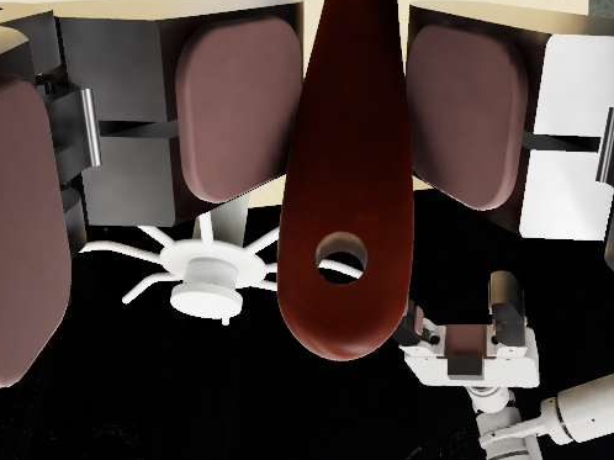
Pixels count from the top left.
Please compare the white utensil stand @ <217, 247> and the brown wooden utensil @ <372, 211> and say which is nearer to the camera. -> The brown wooden utensil
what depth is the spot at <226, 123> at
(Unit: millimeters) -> 111 mm
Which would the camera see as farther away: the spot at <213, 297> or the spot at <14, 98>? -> The spot at <213, 297>
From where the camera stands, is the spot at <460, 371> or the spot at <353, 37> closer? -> The spot at <353, 37>
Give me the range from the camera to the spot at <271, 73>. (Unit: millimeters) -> 118 mm
